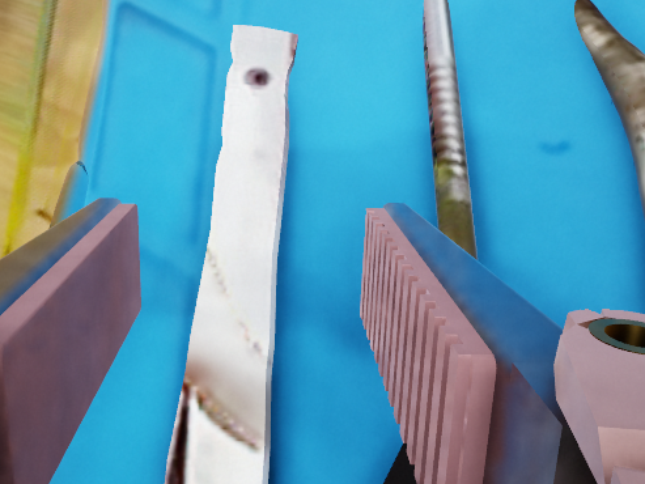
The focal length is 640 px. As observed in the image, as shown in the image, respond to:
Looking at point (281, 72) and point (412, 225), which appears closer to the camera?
point (412, 225)

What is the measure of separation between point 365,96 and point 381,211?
5.6 centimetres

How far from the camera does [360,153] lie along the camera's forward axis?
5.83 inches

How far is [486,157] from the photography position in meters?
0.148

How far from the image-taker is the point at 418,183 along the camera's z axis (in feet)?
0.479

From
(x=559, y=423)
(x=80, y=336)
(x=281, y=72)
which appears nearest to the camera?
(x=559, y=423)

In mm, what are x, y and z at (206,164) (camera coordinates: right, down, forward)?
(-27, -18, 145)

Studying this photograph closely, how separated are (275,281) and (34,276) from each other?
6.9 centimetres

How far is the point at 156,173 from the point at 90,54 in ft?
0.465

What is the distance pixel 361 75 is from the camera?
15.4 cm

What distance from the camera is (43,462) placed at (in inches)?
2.46

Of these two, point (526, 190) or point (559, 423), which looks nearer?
point (559, 423)

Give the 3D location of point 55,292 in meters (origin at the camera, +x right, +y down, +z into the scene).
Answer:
(-0.028, 0.005, 0.065)

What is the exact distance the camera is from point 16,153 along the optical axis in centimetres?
23.5

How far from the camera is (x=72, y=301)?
7.1 centimetres

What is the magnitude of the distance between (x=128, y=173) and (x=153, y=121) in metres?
0.015

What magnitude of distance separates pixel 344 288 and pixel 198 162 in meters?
0.045

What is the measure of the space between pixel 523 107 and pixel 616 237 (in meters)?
0.035

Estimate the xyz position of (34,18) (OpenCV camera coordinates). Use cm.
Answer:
(-12.4, -9.6, 26.1)

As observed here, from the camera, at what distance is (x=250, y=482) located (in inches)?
4.50

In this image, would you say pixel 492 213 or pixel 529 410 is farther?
pixel 492 213

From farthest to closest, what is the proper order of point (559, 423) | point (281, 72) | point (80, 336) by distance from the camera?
1. point (281, 72)
2. point (80, 336)
3. point (559, 423)

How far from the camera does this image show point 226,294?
129mm
